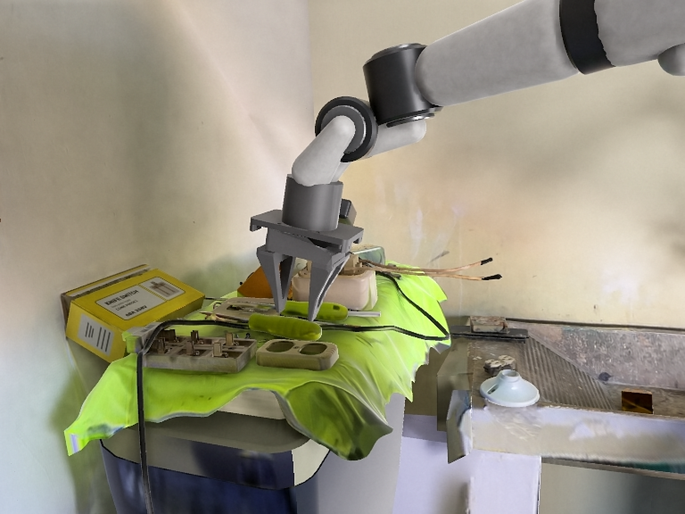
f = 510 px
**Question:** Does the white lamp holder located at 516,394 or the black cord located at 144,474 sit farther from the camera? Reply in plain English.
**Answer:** For the white lamp holder located at 516,394 versus the black cord located at 144,474, the deeper object is the white lamp holder.

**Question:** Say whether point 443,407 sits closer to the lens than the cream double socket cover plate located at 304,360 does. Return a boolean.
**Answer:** False

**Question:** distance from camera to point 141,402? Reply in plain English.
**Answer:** The camera's distance to point 141,402 comes out to 0.520 m.

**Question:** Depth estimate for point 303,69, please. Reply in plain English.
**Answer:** Along the camera's viewing axis, point 303,69 is 1.320 m out.

